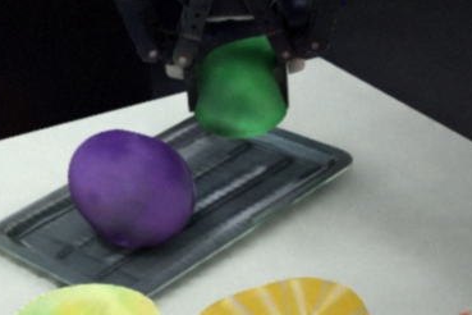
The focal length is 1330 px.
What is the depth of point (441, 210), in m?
0.864
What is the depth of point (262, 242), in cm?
84.8
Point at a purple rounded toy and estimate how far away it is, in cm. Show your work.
Pixel: (146, 191)
Endpoints: (69, 188), (195, 188)
Size in the image = 195 − 69 = 126 px
True size ≈ 8.0 cm
Depth = focal length × true size ÷ size in the image = 1330 × 8.0 ÷ 126 = 84.4 cm
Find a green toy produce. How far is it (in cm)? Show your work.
Pixel: (239, 73)
Endpoints: (224, 45), (247, 138)
Size in the image = √((247 − 224)² + (138 − 45)²) = 96 px
True size ≈ 6.1 cm
Depth = focal length × true size ÷ size in the image = 1330 × 6.1 ÷ 96 = 84.5 cm
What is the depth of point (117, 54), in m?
2.715
